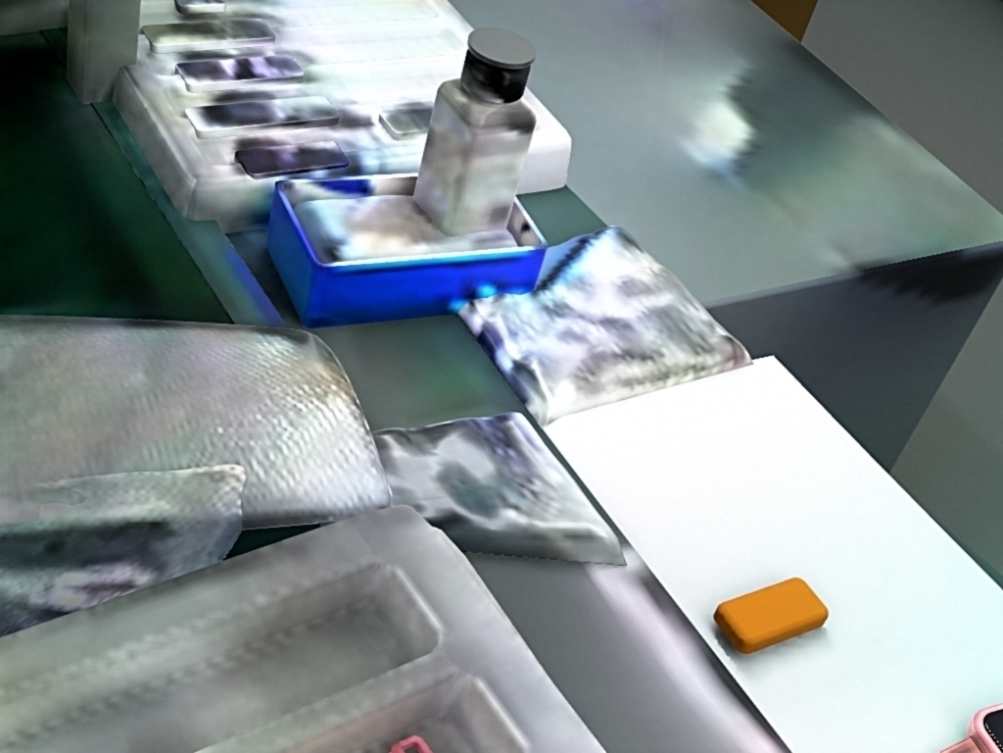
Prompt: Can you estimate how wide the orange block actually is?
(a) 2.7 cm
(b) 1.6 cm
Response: a

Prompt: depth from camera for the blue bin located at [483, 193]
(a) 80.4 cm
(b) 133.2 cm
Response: a

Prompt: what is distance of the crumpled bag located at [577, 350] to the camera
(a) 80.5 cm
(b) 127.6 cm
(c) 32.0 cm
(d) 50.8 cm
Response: a

